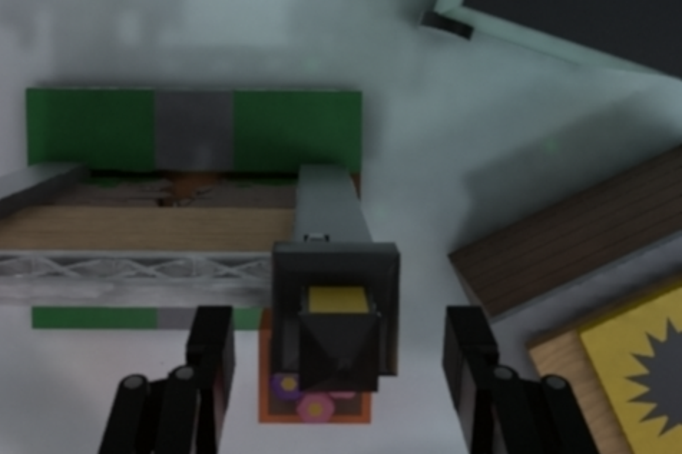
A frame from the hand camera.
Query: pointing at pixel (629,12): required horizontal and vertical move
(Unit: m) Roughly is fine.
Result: right by 0.12 m / up by 0.07 m
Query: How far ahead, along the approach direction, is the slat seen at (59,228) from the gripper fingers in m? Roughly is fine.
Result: 0.09 m
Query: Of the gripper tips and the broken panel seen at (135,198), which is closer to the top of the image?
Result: the broken panel seen at (135,198)
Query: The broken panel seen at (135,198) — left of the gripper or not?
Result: yes
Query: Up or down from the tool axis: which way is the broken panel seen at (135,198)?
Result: down
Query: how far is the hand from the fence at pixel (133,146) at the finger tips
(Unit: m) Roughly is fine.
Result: 0.24 m
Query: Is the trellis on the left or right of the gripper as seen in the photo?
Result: left
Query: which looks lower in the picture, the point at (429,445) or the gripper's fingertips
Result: the point at (429,445)
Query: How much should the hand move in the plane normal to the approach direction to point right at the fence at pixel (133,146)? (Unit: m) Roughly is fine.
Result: left by 0.11 m / down by 0.02 m
